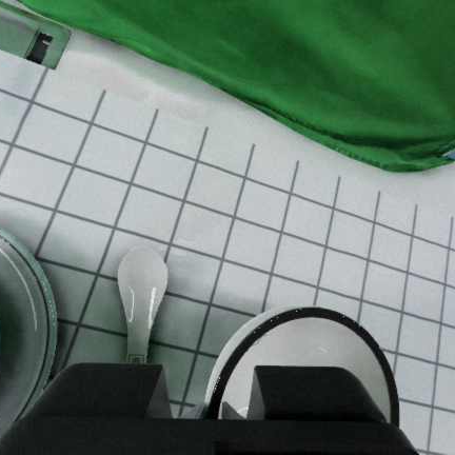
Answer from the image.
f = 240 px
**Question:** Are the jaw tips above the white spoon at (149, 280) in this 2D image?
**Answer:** No.

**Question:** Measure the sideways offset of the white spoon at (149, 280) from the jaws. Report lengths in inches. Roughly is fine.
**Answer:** Left: 2 inches.

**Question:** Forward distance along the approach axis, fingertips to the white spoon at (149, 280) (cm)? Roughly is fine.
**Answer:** About 7 centimeters.

